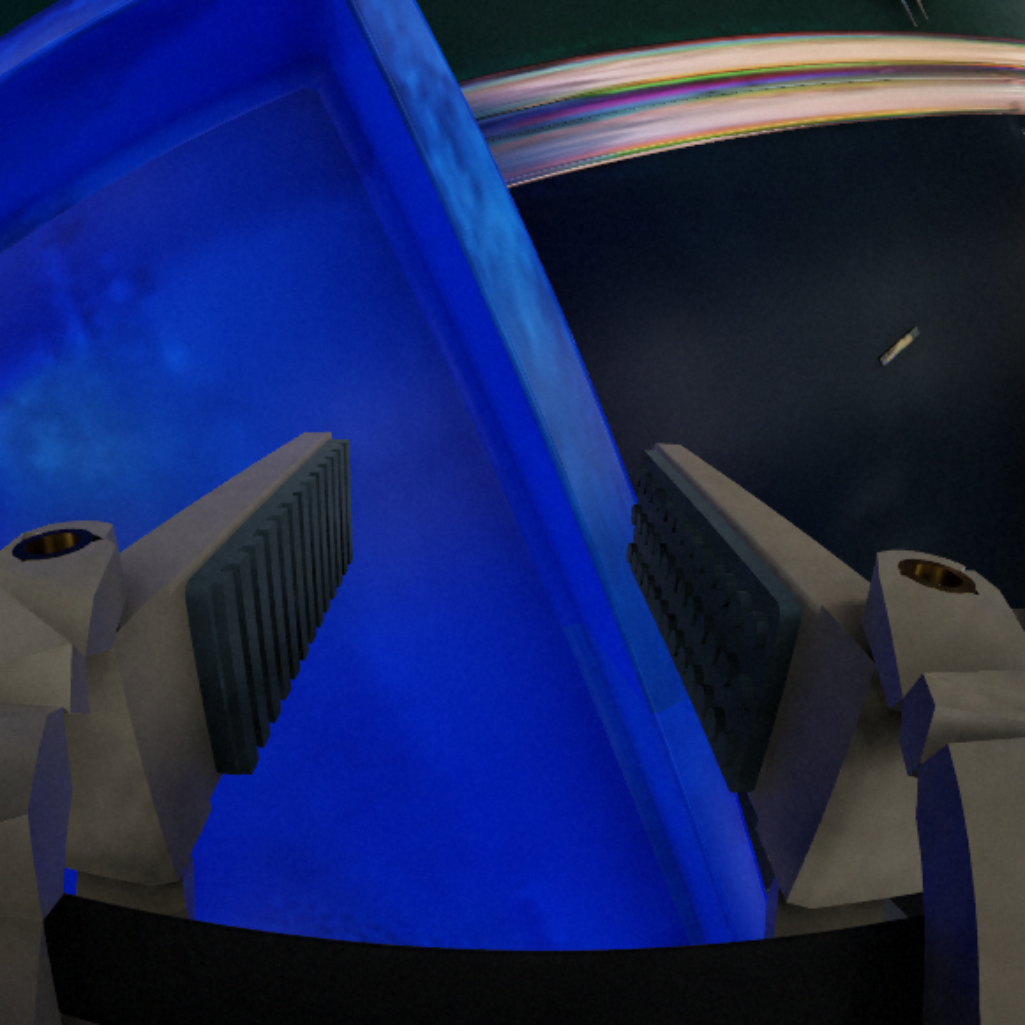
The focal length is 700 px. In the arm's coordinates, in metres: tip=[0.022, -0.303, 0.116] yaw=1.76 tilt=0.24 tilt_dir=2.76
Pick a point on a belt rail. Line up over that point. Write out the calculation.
Belt rail: pixel (764, 85)
Where the gripper would land: (439, 467)
Error right in the image ≈ 0.117 m
Error up in the image ≈ 0.154 m
Image right, in the arm's axes = (cos(yaw), sin(yaw)) = (cos(1.76), sin(1.76)) = (-0.188, 0.982)
Image up, in the arm's axes = (-sin(yaw), cos(yaw)) = (-0.982, -0.188)
Move = error right · image right + error up · image up = 0.117 · (-0.188, 0.982) + 0.154 · (-0.982, -0.188) = (-0.173, 0.086) m
New position = tip + move = (0.022, -0.303) + (-0.173, 0.086) = (-0.151, -0.217) m
Length of the move = √((-0.173)² + 0.086²) = 0.193 m
Lined up already (within 0.02 m)? 0.193 ≥ 0.02, so no
